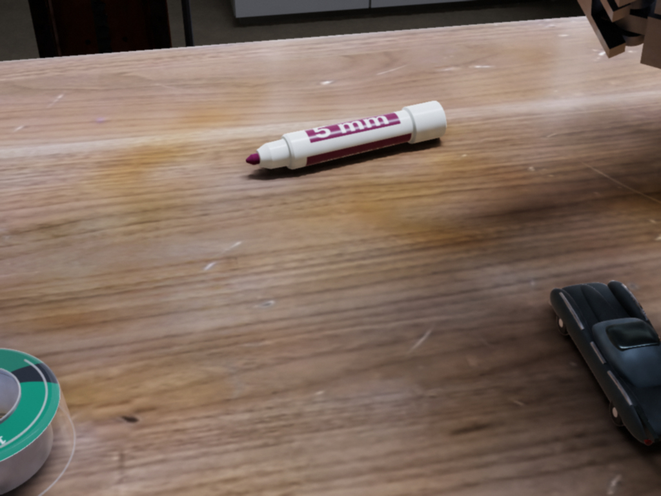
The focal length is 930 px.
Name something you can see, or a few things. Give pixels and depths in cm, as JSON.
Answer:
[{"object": "blue-grey toy car", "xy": [627, 329], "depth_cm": 33.0}]

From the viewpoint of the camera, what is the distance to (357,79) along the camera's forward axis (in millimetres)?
531

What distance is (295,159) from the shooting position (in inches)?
17.41

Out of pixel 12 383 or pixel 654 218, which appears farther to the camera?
pixel 654 218

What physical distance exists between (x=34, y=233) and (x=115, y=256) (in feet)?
0.14

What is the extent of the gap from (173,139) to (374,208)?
0.12m

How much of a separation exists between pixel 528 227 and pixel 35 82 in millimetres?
294

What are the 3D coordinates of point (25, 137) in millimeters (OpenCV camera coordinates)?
(-157, -57, 479)

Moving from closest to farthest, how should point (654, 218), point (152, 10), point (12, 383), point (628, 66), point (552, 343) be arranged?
point (12, 383) → point (552, 343) → point (654, 218) → point (628, 66) → point (152, 10)

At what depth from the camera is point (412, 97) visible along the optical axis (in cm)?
51.3

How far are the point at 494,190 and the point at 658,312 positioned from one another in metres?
0.10

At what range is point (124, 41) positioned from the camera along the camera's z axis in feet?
3.36

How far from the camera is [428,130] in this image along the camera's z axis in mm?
463

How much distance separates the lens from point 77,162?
1.507 ft

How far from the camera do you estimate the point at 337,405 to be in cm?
32.6

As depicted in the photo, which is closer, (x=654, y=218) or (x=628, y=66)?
(x=654, y=218)

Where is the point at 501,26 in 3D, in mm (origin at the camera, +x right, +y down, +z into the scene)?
(109, -140, 590)

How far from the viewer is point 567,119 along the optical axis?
49.3 cm
